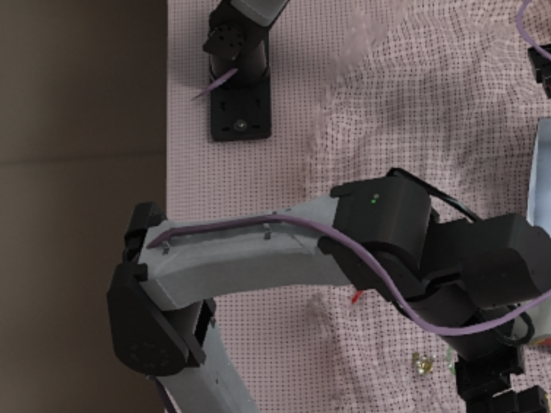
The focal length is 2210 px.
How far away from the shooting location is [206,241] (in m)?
1.79

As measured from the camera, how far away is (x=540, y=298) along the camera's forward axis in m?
1.68

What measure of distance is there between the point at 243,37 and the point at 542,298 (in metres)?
0.84

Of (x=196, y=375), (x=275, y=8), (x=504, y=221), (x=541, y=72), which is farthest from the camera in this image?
(x=275, y=8)

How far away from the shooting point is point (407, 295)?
1.74 m

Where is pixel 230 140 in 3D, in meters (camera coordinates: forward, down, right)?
(2.500, -0.074, -0.051)

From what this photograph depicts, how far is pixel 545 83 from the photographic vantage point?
2.22 m

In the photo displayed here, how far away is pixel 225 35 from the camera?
244.9cm

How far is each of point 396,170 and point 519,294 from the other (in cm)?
14.0

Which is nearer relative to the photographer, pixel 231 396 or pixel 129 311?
pixel 129 311

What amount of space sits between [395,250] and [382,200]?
0.04 m

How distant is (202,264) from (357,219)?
142mm

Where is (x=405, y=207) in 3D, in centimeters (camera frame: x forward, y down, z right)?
(172.2, 0.1, 10.1)

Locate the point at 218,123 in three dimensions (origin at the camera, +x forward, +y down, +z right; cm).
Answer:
(250.6, -9.4, -6.5)

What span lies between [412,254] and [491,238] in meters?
0.06

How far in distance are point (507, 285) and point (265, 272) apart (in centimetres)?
19.7

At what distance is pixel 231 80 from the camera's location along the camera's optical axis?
2526 millimetres

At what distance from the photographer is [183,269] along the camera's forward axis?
1.79m

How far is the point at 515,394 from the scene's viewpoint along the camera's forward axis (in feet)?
5.93

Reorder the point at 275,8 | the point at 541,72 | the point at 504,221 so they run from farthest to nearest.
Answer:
1. the point at 275,8
2. the point at 541,72
3. the point at 504,221

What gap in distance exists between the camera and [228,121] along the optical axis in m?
2.51

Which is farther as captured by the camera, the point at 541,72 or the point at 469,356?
the point at 541,72

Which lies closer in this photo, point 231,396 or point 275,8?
point 231,396
